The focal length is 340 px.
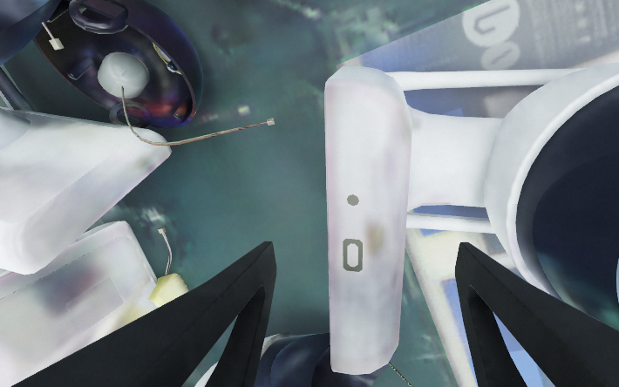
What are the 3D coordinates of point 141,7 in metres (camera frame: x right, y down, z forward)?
(-0.084, -0.098, 0.192)

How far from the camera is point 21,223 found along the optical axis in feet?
0.60

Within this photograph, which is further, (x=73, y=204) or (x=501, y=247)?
(x=501, y=247)

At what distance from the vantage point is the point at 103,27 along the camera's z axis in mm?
179

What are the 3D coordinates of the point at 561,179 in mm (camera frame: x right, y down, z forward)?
(89, -5, 106)

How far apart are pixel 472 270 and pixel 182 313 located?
76 millimetres

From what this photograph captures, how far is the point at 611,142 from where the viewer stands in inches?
3.66

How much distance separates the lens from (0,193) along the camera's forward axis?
0.20 metres

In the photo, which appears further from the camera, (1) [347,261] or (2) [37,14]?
(2) [37,14]

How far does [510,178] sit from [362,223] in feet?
0.25

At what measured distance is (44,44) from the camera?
0.725ft

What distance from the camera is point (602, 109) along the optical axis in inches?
4.07

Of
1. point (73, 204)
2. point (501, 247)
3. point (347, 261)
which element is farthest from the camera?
point (501, 247)

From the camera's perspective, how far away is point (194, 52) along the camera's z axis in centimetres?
21.6

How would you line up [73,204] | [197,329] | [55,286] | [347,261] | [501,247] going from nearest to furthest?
1. [197,329]
2. [347,261]
3. [73,204]
4. [501,247]
5. [55,286]

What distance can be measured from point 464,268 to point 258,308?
65 millimetres

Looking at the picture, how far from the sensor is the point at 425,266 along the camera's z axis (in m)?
0.25

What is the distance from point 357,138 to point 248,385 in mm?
75

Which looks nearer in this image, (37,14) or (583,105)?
(583,105)

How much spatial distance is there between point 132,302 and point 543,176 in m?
0.33

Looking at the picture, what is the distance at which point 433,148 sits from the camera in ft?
0.55

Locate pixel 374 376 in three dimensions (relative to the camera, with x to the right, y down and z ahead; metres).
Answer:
(0.058, 0.152, 0.284)

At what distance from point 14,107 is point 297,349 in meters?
0.26
